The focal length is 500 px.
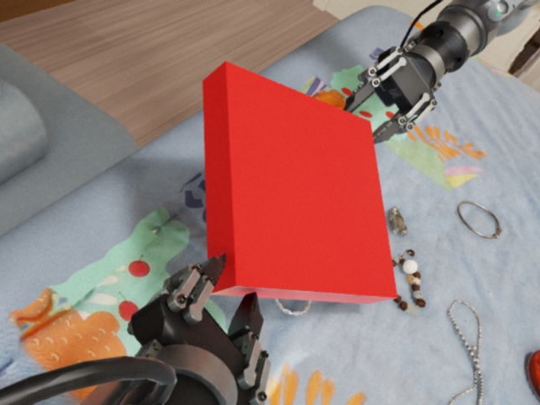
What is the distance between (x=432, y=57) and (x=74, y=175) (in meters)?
0.601

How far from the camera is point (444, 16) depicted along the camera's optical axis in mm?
638

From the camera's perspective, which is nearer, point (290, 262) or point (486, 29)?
point (290, 262)

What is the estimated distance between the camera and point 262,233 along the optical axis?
41.3 cm

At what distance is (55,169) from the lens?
33.32 inches

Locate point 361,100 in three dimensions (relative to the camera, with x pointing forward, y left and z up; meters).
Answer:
(0.576, -0.106, 0.117)

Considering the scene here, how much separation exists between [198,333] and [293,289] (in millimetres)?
139

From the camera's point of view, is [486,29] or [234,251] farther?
[486,29]

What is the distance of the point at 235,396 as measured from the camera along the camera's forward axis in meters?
0.266

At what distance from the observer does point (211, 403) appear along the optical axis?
0.804 feet

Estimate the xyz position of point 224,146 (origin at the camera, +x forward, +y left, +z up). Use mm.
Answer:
(425, 38, 48)

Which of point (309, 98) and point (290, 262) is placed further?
point (309, 98)

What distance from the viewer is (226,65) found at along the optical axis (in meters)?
0.446

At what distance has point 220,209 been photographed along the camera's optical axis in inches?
16.28

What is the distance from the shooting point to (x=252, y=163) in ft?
1.411

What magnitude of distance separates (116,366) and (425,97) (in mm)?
561

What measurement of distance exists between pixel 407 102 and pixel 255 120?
0.797 feet
